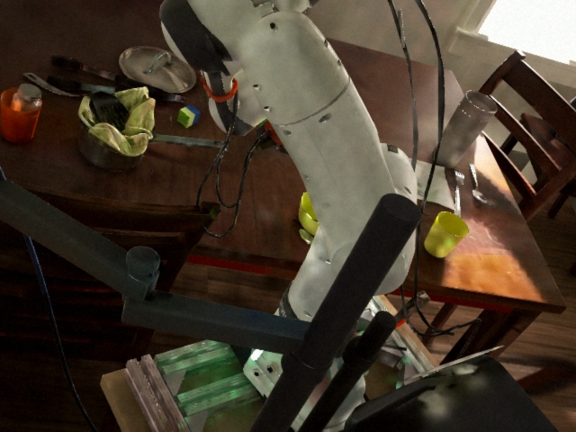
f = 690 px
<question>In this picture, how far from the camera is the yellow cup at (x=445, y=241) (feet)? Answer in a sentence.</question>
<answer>The image puts the yellow cup at (x=445, y=241) at a depth of 5.0 ft.</answer>
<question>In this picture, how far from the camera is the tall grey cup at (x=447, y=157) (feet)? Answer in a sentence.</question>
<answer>The image puts the tall grey cup at (x=447, y=157) at a depth of 6.0 ft.</answer>
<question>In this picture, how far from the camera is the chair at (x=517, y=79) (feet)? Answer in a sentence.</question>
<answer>The image puts the chair at (x=517, y=79) at a depth of 6.9 ft.</answer>
